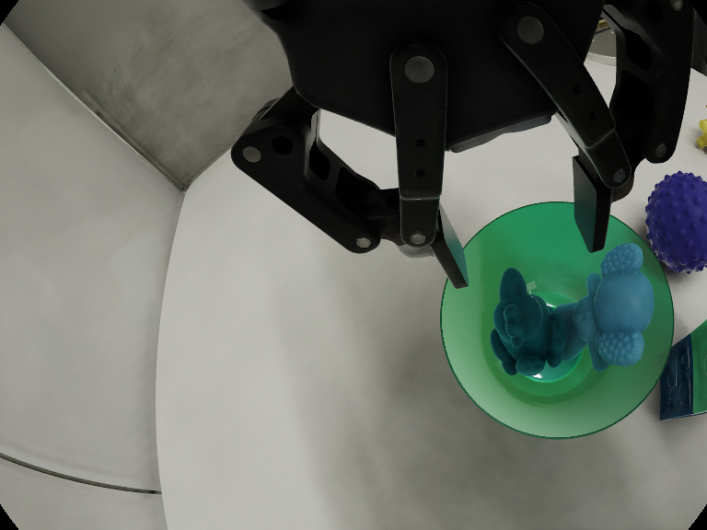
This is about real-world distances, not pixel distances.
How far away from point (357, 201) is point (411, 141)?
44mm

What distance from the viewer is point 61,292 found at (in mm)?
314

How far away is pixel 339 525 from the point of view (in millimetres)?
188

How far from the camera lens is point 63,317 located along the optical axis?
0.982 ft

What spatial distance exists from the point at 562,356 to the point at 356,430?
181mm

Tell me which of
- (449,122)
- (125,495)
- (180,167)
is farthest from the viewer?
(180,167)

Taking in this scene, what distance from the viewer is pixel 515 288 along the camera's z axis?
0.546 ft

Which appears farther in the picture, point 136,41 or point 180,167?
point 180,167

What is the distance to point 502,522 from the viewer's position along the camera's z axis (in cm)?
13.9

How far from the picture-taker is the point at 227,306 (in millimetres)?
415

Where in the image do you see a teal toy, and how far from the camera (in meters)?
[515, 319], 0.153 meters

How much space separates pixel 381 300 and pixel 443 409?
0.125 m

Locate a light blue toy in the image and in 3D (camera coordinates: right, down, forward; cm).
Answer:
(607, 322), at (15.2, 3.4, 12.8)

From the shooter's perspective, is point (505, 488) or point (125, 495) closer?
point (505, 488)

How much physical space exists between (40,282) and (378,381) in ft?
1.744

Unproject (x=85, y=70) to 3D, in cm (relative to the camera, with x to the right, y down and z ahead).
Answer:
(-80.0, -58.1, 47.0)

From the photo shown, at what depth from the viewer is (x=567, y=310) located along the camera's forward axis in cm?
17.5

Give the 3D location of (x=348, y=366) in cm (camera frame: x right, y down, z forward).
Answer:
(-0.5, 9.9, 27.4)

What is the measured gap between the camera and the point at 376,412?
237mm
